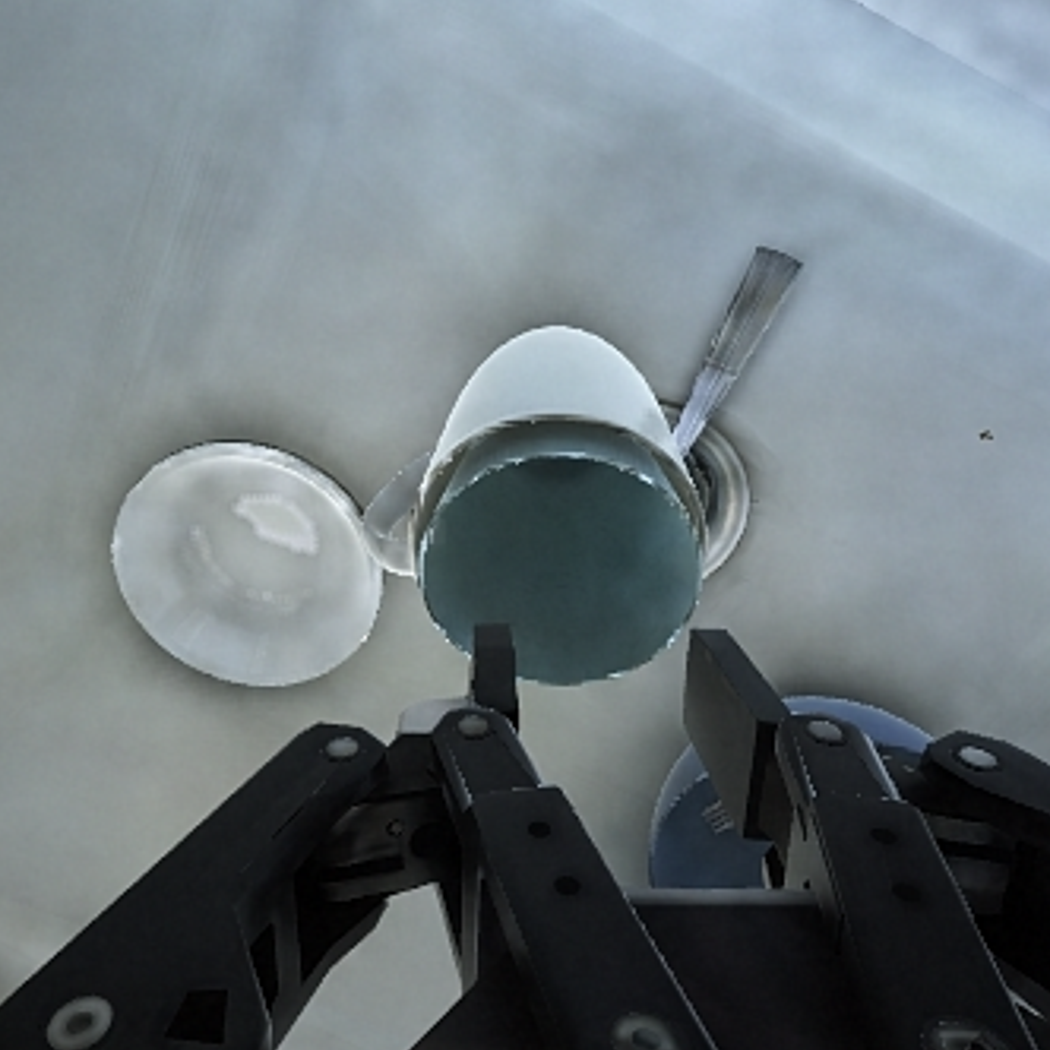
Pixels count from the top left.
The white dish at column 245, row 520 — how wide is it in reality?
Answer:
roughly 13.7 cm
